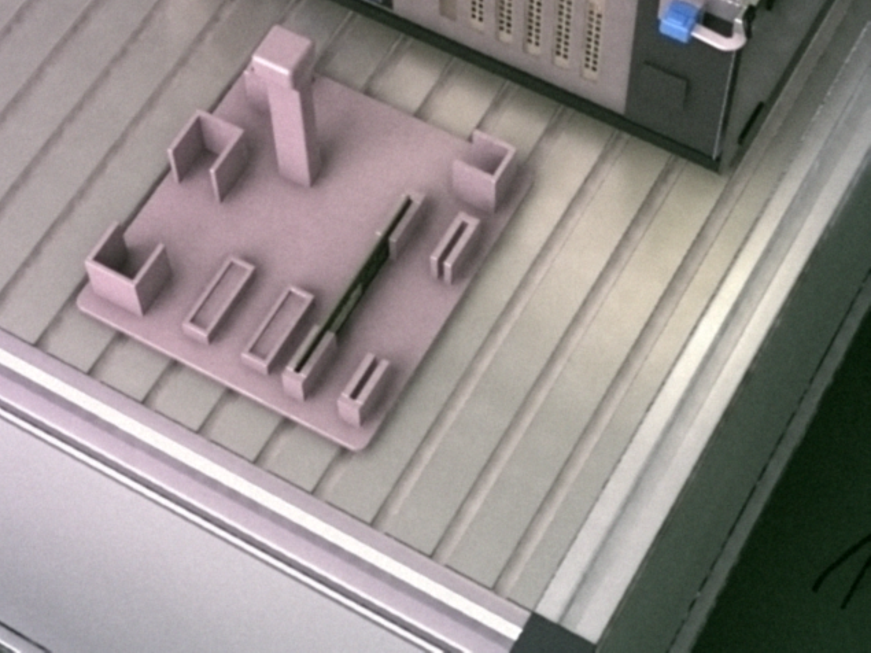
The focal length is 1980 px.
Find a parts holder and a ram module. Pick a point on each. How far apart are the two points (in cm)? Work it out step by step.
Parts holder: pixel (189, 272), depth ≈ 123.7 cm
Ram module: pixel (368, 270), depth ≈ 120.6 cm
Offset across the image ≈ 11.1 cm
Depth offset = 123.7 - 120.6 = 3.1 cm
Distance = √(offset across the image² + depth offset²) = √(11.1² + 3.1²) = 11.5 cm
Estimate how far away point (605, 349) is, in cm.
120.1
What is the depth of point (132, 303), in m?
1.214
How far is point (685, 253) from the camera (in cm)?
123.2
